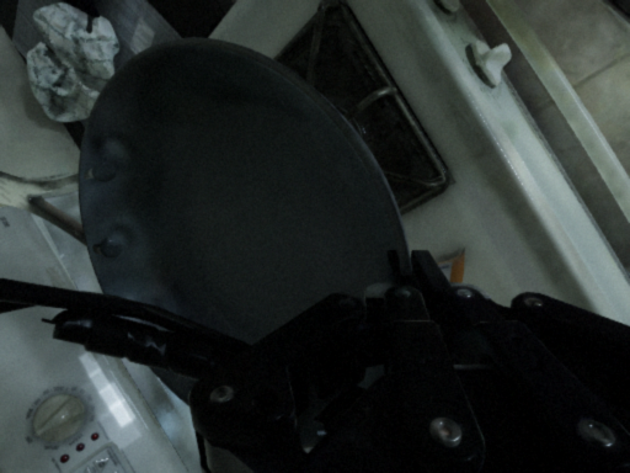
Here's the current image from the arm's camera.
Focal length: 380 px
- depth to the burner knob located at (478, 52): 36.9 cm
- depth at the grate located at (325, 5): 35.5 cm
- distance the oven knob located at (57, 425) to the grate located at (325, 5): 53.7 cm
- the crumpled white cloth located at (74, 89) vs the spot at pixel (99, 404) depth delta: 28.6 cm
- the oven knob located at (57, 425) distance to camera: 44.5 cm
- the spot at pixel (67, 281) depth: 52.3 cm
- the spot at pixel (394, 424) observed depth: 7.8 cm
- the spot at pixel (199, 128) distance to camera: 21.8 cm
